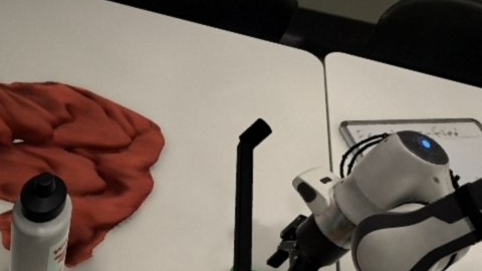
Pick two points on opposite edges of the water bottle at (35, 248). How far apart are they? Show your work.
True size ≈ 7.9 cm
Edge pixels: (10, 247), (66, 251)
Size in the image = √((66 - 10)² + (251 - 247)²) = 56 px
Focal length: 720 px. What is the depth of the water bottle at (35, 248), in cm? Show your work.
Depth = focal length × true size / size in the image = 720 × 7.9 / 56 = 101.6 cm
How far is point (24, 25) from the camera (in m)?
1.48
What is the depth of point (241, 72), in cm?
153.4
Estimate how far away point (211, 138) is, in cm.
138.0
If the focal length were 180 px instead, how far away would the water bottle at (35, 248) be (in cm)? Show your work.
Depth = focal length × true size / size in the image = 180 × 7.9 / 56 = 25.4 cm
